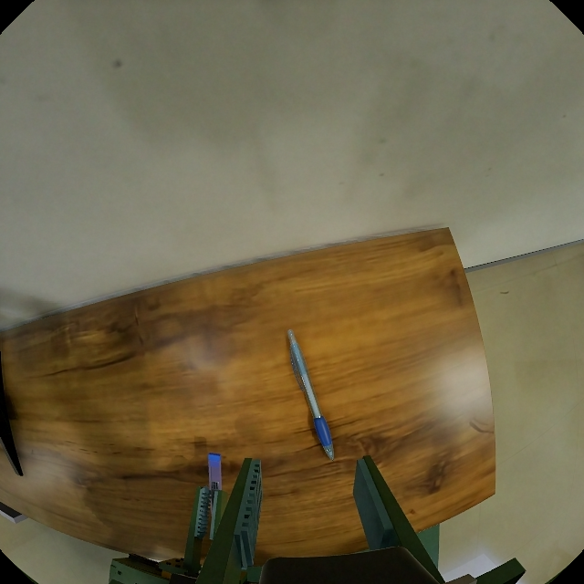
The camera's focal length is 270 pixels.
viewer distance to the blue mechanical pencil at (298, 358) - 23.4 cm.
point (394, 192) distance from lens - 18.7 cm.
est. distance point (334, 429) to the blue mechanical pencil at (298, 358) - 7.9 cm.
